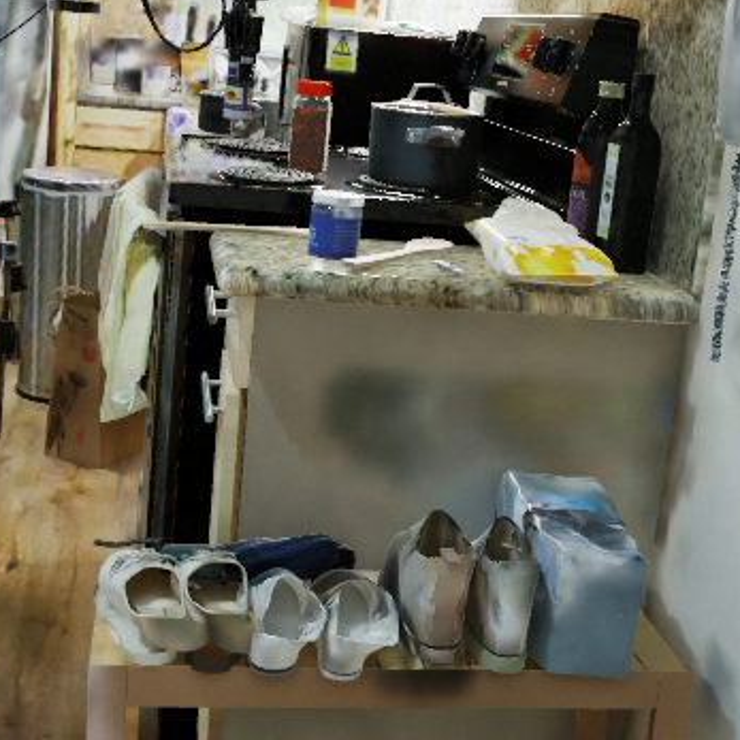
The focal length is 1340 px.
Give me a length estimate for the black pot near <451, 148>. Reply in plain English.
It measures roughly 0.17 m.
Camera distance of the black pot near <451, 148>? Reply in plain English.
Close to 2.00 m.
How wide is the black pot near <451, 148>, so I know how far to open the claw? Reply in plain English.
Somewhere near 0.11 m.
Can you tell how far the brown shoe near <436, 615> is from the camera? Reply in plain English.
Around 1.49 m.
